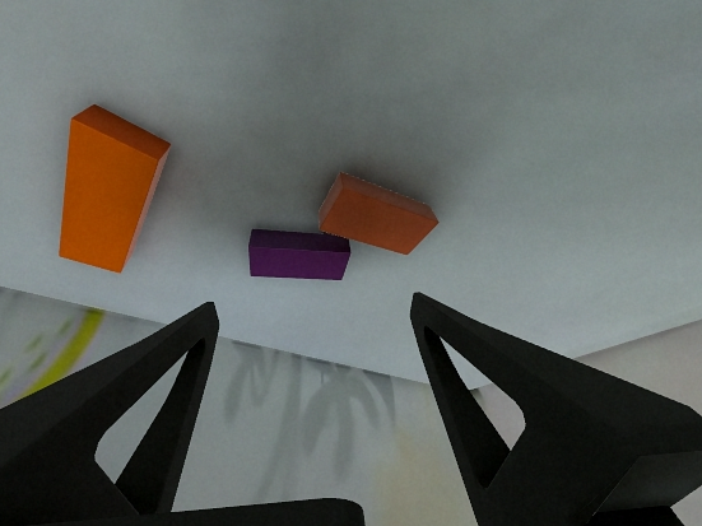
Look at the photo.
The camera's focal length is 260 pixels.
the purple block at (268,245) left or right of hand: left
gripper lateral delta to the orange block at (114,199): 8.7 centimetres left
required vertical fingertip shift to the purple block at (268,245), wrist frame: 1.1 centimetres up
